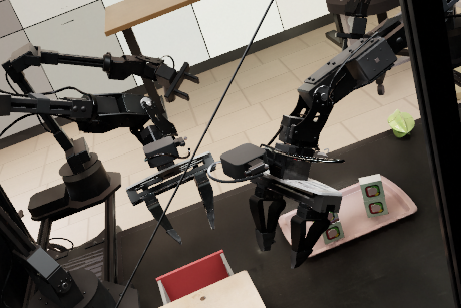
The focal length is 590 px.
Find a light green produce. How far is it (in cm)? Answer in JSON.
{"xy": [399, 128], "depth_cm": 121.5}
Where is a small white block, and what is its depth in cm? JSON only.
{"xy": [373, 193], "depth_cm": 100.8}
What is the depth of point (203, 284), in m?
0.950
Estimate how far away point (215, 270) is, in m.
0.945
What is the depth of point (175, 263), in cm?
112.3
